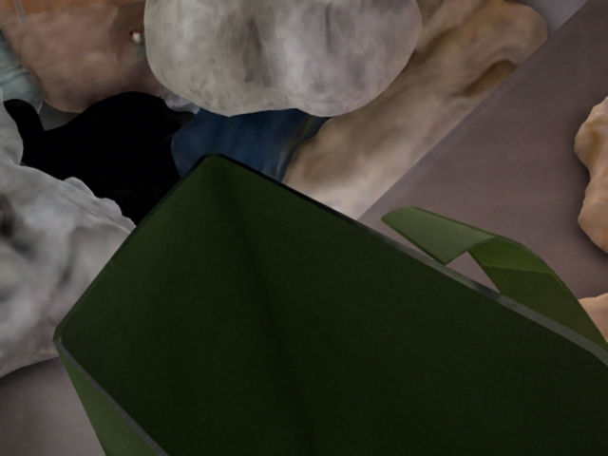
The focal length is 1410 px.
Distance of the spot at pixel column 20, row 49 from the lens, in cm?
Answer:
I'd estimate 96 cm.
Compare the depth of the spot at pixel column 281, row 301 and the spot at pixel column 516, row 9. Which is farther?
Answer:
Looks like the spot at pixel column 516, row 9.
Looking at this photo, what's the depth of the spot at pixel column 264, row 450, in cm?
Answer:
Its depth is about 58 cm.
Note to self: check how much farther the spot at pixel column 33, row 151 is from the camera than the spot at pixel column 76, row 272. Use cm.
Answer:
by 18 cm
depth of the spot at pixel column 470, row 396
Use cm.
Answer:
Around 44 cm.
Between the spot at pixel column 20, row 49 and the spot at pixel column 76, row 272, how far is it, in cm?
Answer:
roughly 28 cm
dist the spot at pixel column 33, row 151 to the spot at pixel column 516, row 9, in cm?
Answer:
Around 32 cm, point to point.
